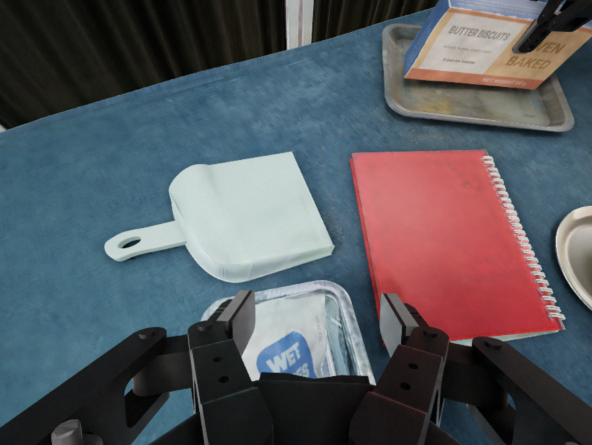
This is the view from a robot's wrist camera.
the light green dustpan near column 255, row 240 vs the spot at column 121, row 59, which is further away

The spot at column 121, row 59, I'd say.

Along the viewing direction, how far away is the spot at column 479, row 96?

That's 0.398 metres.

Need to know if the spot at column 73, row 2 is further from the camera than the spot at column 425, row 236. Yes or no?

Yes.

the spot at column 560, row 432 vs the spot at column 144, row 74, which is further away

The spot at column 144, row 74 is the more distant one.

Please report the distance between the lens and the spot at column 524, row 373.

Estimated at 0.079 metres.

The spot at column 560, row 432 from the light green dustpan near column 255, row 240, distance?

0.232 metres

